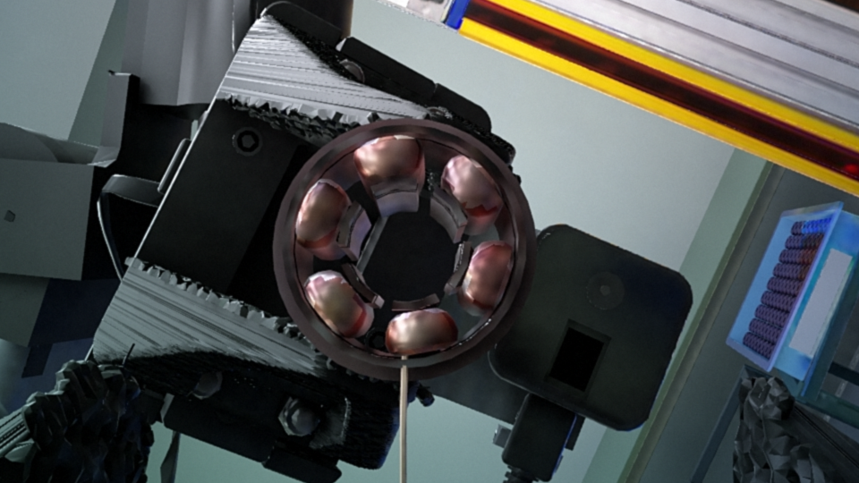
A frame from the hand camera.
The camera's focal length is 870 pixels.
1. How far away from the fingertips is the spot at pixel (62, 337)? Reply in plain English.
Approximately 0.226 m.
2. Which one's closer to my fingers, the spot at pixel (302, 115) or the copper wound stator at (346, 158)? Reply in plain English.
The answer is the copper wound stator at (346, 158).
3. Question for the scene: gripper goes 0.02 m ahead in its facing direction — is the spot at pixel (410, 113) still beyond it? (Y/N)
Y
4. how far is the spot at pixel (410, 113) off the gripper centerline, left or right? Reply in plain English.
Just about 0.005 m left.
5. Compute the up-down displacement of the spot at pixel (410, 113) from the gripper's pointing axis in the gripper's frame. Reply in plain English.
Jog 0.016 m up.
